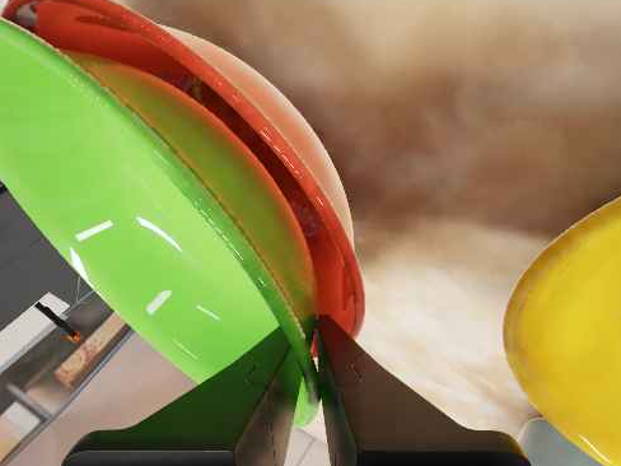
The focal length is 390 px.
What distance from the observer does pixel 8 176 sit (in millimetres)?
178

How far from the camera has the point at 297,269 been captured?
111 mm

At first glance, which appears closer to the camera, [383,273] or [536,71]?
[536,71]

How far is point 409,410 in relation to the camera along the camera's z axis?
0.230 ft

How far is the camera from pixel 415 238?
17.5 centimetres

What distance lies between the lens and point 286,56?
0.488 ft

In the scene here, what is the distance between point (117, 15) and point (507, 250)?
0.147 metres

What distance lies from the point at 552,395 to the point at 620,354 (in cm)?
2.9

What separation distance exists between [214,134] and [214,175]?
0.054 feet

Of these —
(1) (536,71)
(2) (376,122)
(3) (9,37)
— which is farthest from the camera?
(2) (376,122)

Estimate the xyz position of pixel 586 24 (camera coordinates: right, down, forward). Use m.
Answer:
(0.067, -0.050, 0.094)

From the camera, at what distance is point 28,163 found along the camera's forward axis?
0.578ft

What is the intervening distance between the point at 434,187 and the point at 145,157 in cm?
12.8

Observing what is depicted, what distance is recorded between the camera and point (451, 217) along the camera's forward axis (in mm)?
156

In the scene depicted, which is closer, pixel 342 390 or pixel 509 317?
pixel 342 390

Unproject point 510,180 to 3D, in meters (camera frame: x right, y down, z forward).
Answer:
(0.068, -0.018, 0.131)

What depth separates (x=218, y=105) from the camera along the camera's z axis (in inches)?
6.73
